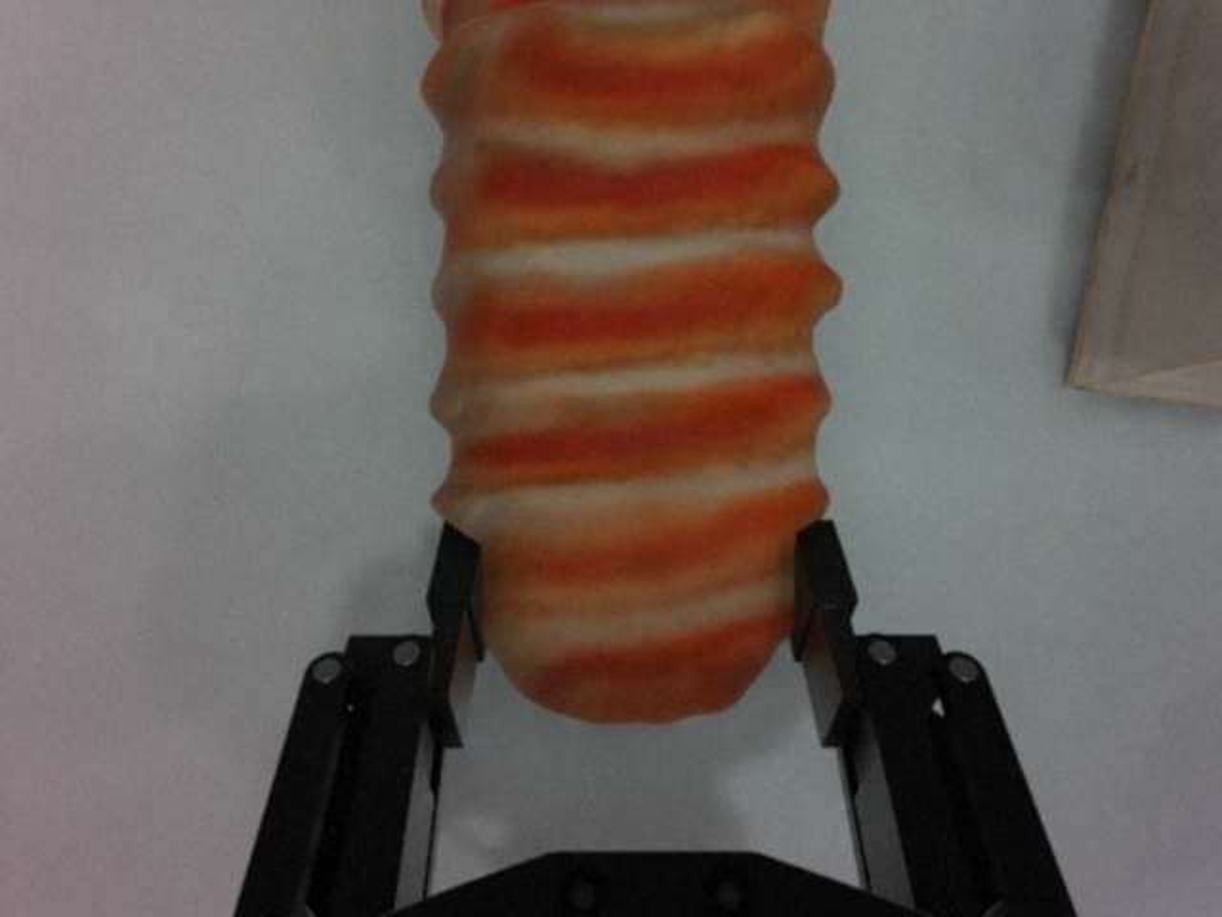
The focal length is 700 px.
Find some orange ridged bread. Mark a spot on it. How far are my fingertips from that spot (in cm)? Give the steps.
Where the fingertips would meet: at (636, 556), depth ≈ 12.1 cm
Orange ridged bread: at (577, 342), depth ≈ 10.4 cm
Ahead = object depth − fingertip depth = 10.4 − 12.1 = -1.7 cm
Right of the fingertips ≈ -0.9 cm
Down from the fingertips ≈ -3.4 cm
Distance = √(ahead² + right² + down²) = √((-1.7)² + (-0.9)² + (-3.4)²) = 3.9 cm
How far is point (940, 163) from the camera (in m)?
0.15
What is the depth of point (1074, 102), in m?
0.15
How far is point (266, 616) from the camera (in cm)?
16.6
